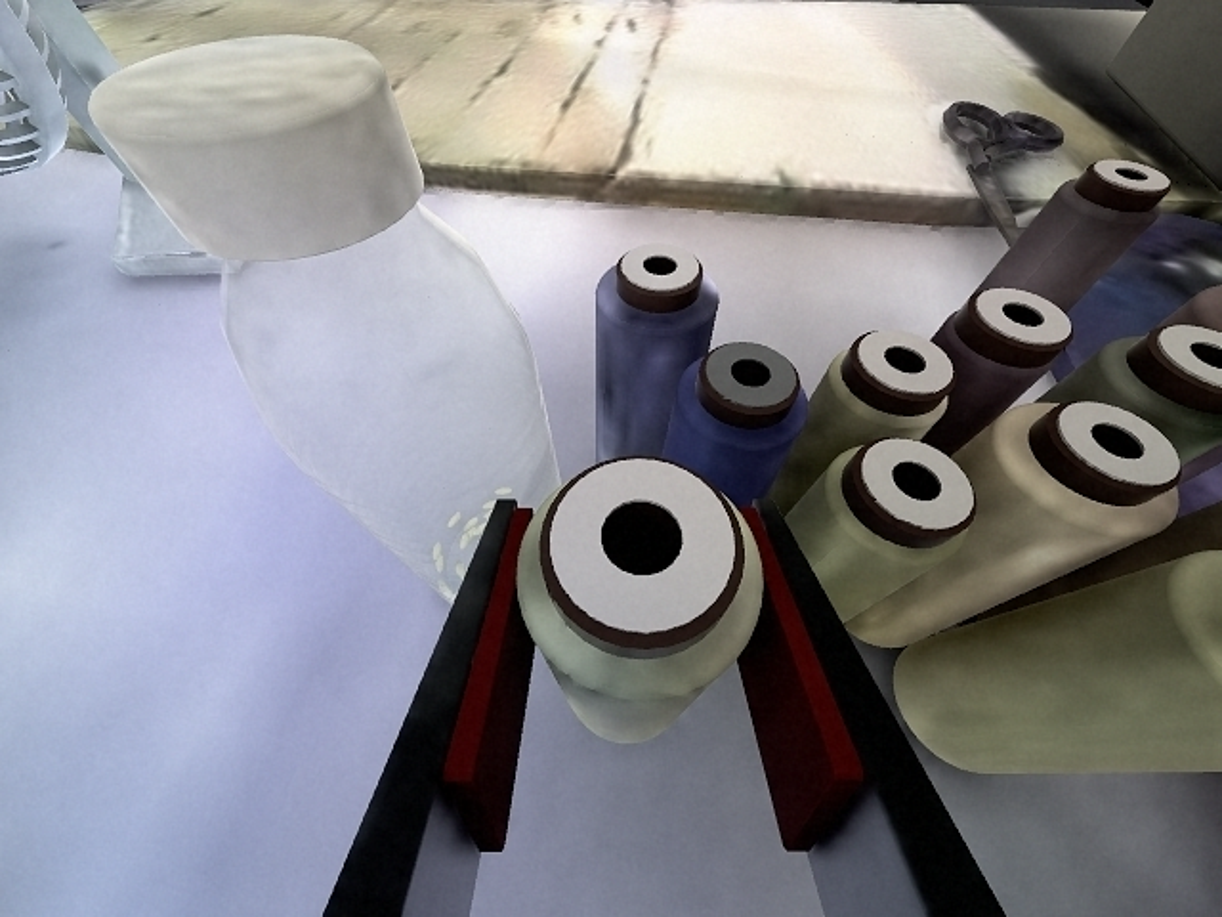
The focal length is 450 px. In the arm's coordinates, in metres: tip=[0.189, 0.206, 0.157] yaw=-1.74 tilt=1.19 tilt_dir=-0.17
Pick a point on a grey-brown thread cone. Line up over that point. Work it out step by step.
Grey-brown thread cone: at (1095, 214)
Where the gripper would land: (621, 665)
Error right in the image: about 0.179 m
Error up in the image: about 0.138 m
Image right, in the arm's axes = (cos(yaw), sin(yaw)) = (cos(-1.74), sin(-1.74)) = (-0.168, -0.986)
Image up, in the arm's axes = (-sin(yaw), cos(yaw)) = (0.986, -0.168)
Move = error right * image right + error up * image up = 0.179 * (-0.168, -0.986) + 0.138 * (0.986, -0.168) = (0.106, -0.200) m
Target = tip + move = (0.189, 0.206) + (0.106, -0.200) = (0.295, 0.006) m
Length of the move = sqrt(0.106^2 + (-0.200)^2) = 0.226 m
Lined up already (within 0.02 m)? 0.226 >= 0.02, so no
